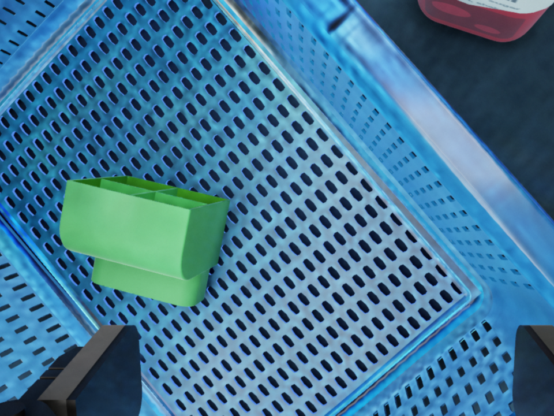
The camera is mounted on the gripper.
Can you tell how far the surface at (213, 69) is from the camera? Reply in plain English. Roughly 35.7 cm from the viewpoint.
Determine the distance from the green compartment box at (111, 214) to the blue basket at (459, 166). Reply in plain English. I'd say 16.3 cm.
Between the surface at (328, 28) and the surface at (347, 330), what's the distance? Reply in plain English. Roughly 17.5 cm in a straight line.
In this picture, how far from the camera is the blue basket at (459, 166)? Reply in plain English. Depth: 23.6 cm.
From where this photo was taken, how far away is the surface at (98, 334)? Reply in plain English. That's 14.0 cm.
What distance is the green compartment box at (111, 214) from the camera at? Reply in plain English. Close to 30.8 cm.
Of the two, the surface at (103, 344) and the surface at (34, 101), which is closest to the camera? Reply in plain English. That's the surface at (103, 344).
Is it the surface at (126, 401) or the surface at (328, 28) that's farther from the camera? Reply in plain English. The farther one is the surface at (328, 28).
